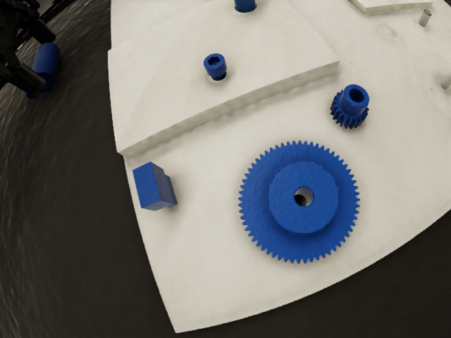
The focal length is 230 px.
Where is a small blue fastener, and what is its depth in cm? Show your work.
Pixel: (214, 65)
Edges: (205, 70), (226, 64)
Apparent size = sqrt((226 - 205)^2 + (70 - 64)^2) = 22 px
Real size ≈ 1.2 cm
Depth = focal length * real size / apparent size = 230 * 1.2 / 22 = 12.5 cm
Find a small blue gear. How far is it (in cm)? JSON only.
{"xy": [348, 103], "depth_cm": 10.4}
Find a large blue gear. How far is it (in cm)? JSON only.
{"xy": [266, 182], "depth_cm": 11.2}
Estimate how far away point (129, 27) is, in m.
0.19
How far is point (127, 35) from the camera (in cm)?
18.3
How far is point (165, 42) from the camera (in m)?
0.15
